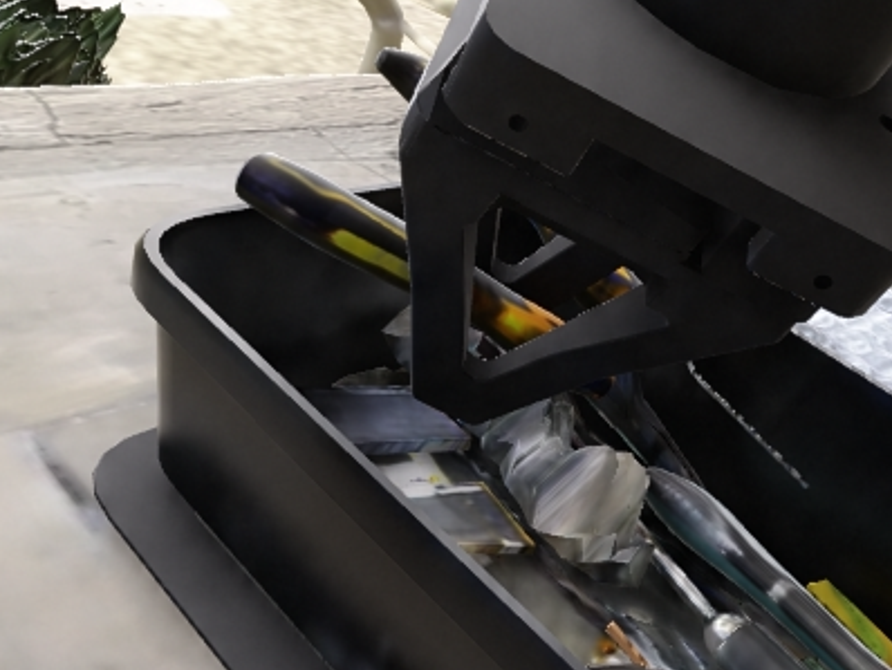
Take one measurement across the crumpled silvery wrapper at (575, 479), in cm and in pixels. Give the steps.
Actual size ≈ 2.1 cm
Endpoints: (529, 526), (609, 446)
Size in pixels = √((609 - 529)² + (526 - 446)²) = 113 px
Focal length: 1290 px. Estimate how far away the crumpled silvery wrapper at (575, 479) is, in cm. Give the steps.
Depth = focal length × actual size / size in pixels = 1290 × 2.1 / 113 = 24.0 cm
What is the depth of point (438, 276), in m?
0.21
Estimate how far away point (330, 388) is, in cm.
26.5
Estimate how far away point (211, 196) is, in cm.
35.4
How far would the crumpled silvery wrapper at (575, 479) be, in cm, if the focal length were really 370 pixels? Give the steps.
Depth = focal length × actual size / size in pixels = 370 × 2.1 / 113 = 6.9 cm
